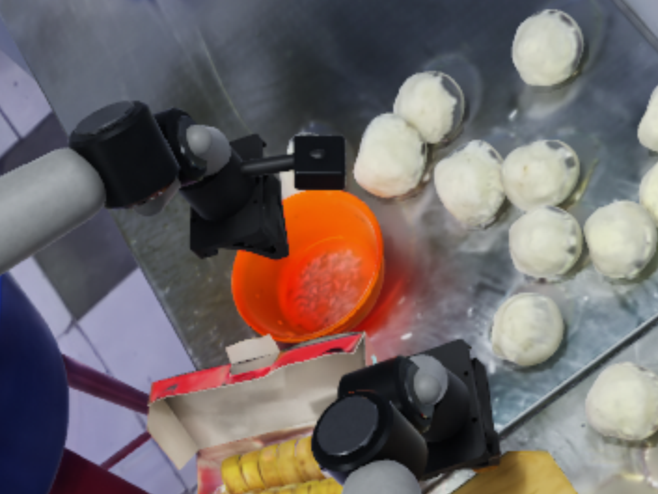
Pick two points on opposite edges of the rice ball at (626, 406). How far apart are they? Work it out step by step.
True size ≈ 6.7 cm
Edge pixels: (616, 438), (640, 365)
Apparent size = √((640 - 616)² + (438 - 365)²) = 77 px
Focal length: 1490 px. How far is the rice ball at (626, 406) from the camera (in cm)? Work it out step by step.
Depth = focal length · true size / apparent size = 1490 · 6.7 / 77 = 129.6 cm
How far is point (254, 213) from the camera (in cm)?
121.4
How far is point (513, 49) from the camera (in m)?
1.480
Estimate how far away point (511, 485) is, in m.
1.256
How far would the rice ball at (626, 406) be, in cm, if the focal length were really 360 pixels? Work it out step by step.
Depth = focal length · true size / apparent size = 360 · 6.7 / 77 = 31.3 cm
